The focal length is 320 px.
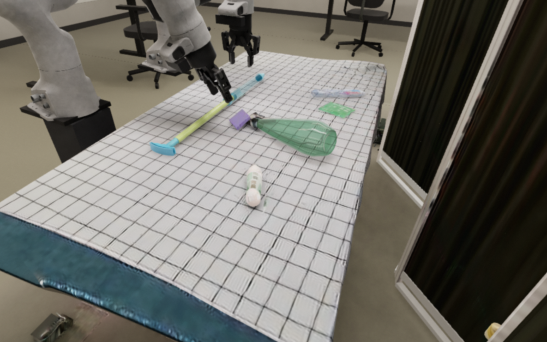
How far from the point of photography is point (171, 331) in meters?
0.462

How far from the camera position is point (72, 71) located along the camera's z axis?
0.919 m

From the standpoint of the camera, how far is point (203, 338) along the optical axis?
455 mm

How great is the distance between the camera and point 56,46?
2.829 ft

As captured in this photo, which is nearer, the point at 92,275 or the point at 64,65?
the point at 92,275

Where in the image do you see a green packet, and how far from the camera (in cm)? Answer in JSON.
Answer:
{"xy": [340, 112], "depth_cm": 106.8}

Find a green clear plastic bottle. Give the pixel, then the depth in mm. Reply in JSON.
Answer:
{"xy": [295, 132], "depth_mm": 812}

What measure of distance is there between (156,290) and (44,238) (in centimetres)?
26.0

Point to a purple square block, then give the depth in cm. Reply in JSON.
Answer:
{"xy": [236, 123], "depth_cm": 95.7}

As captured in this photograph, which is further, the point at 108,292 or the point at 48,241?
the point at 48,241

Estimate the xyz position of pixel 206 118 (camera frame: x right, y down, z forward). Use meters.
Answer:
(-0.207, -0.160, 0.969)

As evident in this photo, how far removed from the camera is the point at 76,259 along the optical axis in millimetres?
556

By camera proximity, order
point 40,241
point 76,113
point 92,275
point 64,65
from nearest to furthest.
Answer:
point 92,275 < point 40,241 < point 64,65 < point 76,113

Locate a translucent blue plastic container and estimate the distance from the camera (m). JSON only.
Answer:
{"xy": [315, 93], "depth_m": 1.171}

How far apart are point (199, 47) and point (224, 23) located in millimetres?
279

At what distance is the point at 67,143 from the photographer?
1013 mm

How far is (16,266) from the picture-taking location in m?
0.540

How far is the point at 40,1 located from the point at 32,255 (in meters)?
0.633

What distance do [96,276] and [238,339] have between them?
0.266 metres

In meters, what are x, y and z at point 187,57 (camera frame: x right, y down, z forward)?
(-0.214, -0.283, 0.787)

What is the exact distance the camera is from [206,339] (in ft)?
1.491
